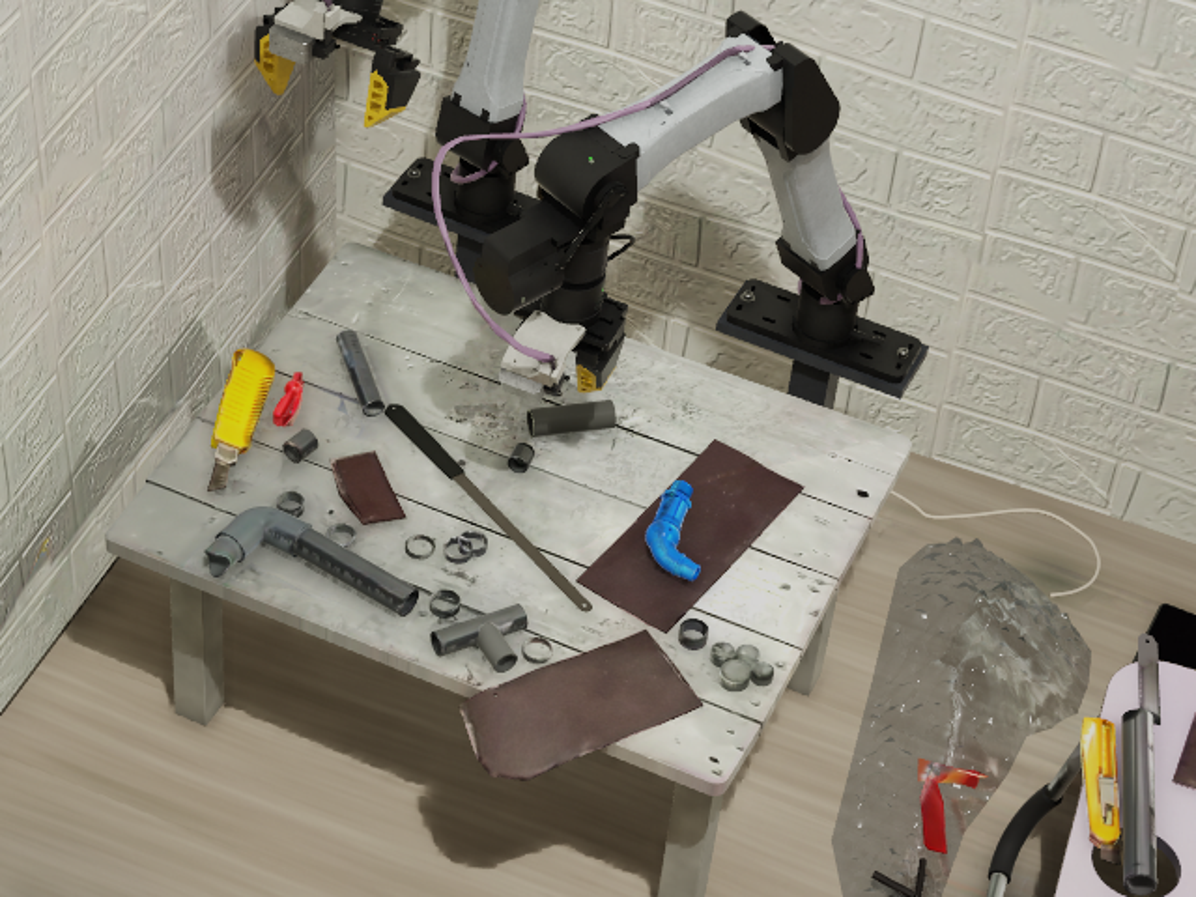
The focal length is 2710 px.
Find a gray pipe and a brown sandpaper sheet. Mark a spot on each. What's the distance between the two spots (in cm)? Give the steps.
Gray pipe: pixel (303, 539), depth ≈ 255.3 cm
Brown sandpaper sheet: pixel (583, 684), depth ≈ 248.9 cm
Gap in the image plane ≈ 29.5 cm
Depth gap = 255.3 - 248.9 = 6.4 cm
Straight-line distance = √(gap in the image plane² + depth gap²) = √(29.5² + 6.4²) = 30.2 cm
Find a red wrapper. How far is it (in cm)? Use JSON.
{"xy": [933, 817], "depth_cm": 277.9}
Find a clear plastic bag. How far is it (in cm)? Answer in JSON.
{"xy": [967, 604], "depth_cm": 291.2}
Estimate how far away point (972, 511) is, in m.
3.146
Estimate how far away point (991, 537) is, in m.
3.117
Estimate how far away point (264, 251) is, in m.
3.126
